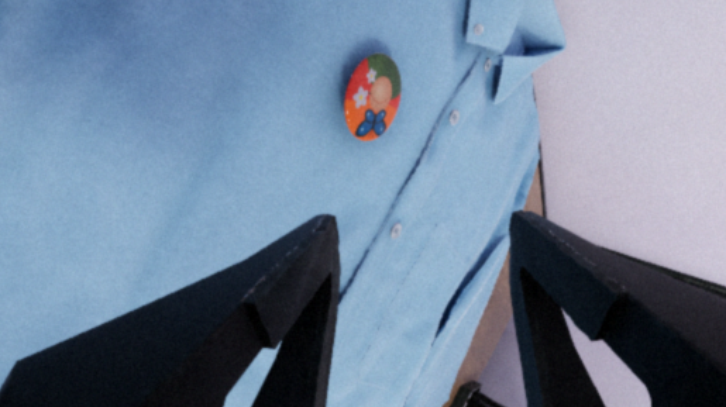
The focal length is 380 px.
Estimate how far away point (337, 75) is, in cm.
16.8
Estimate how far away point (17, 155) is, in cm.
6.2
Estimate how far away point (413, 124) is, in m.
0.229
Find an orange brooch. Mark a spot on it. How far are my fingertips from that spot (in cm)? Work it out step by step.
Where the fingertips would meet: pixel (425, 235), depth: about 9.4 cm
Orange brooch: pixel (375, 80), depth: about 17.5 cm
Forward = object depth - fingertip depth = 17.5 - 9.4 = 8.1 cm
Right of the fingertips: about -2.1 cm
Down from the fingertips: about -5.6 cm
Straight-line distance = sqrt(forward^2 + right^2 + down^2) = sqrt(8.1^2 + (-2.1)^2 + (-5.6)^2) = 10.1 cm
